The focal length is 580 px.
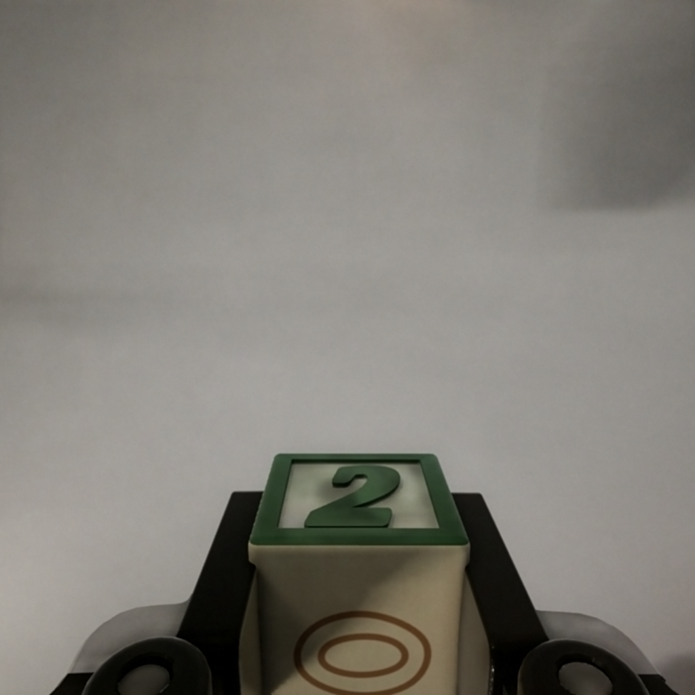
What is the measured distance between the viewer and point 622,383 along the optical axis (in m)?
0.171

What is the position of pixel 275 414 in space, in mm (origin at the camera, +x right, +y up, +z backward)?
(-21, -20, -174)

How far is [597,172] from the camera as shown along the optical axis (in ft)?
0.510

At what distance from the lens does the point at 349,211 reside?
159 millimetres

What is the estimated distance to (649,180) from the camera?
15.6 cm

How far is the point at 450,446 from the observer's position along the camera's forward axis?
0.579 feet

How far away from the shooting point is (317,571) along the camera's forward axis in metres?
0.078

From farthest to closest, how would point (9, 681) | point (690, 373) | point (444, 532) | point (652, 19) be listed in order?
1. point (9, 681)
2. point (690, 373)
3. point (652, 19)
4. point (444, 532)

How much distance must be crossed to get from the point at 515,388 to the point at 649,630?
98 millimetres

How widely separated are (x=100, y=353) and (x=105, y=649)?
11.6cm

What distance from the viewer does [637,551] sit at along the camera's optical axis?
0.609 ft

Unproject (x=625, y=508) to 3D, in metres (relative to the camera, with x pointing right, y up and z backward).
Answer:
(0.086, -0.050, -0.182)

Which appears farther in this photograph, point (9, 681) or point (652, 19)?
point (9, 681)

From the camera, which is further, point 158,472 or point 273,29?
point 158,472

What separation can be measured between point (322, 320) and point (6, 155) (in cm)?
9.5

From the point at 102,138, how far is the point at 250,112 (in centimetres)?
4.0

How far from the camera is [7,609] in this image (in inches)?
7.60

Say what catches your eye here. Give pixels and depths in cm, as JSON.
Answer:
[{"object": "cream cube", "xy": [400, 549], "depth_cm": 7.7}]
